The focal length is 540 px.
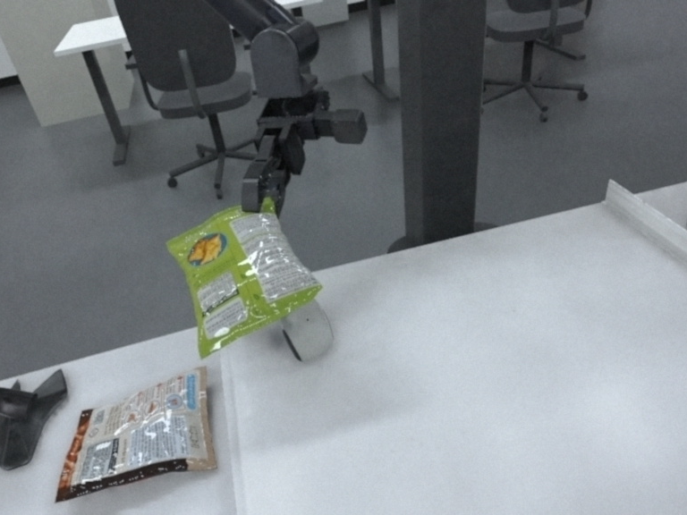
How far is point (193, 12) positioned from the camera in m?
2.31

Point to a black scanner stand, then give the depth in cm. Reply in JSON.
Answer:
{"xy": [17, 443], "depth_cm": 75.4}

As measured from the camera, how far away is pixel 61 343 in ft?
6.65

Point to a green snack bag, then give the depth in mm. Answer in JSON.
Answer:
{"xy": [258, 271], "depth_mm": 685}

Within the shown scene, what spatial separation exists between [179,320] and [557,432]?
1658mm

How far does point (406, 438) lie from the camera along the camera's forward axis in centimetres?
67.0

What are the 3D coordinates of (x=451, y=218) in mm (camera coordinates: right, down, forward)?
(284, -103, 1468)

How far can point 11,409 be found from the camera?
2.517 feet

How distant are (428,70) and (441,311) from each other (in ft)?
2.01

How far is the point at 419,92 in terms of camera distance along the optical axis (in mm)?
1252

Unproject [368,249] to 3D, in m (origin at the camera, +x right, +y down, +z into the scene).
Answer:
(0.105, -0.032, 2.292)

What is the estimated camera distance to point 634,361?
0.73 metres

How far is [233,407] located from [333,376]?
14.2 centimetres

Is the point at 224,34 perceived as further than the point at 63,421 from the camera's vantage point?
Yes

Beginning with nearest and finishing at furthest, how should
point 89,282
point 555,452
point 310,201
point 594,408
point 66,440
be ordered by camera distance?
point 555,452
point 594,408
point 66,440
point 89,282
point 310,201

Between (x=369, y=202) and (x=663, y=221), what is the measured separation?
1.75 meters

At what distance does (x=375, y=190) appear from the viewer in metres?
2.68

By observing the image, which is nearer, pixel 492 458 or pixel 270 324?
pixel 492 458

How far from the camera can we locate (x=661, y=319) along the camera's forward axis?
78.6 cm
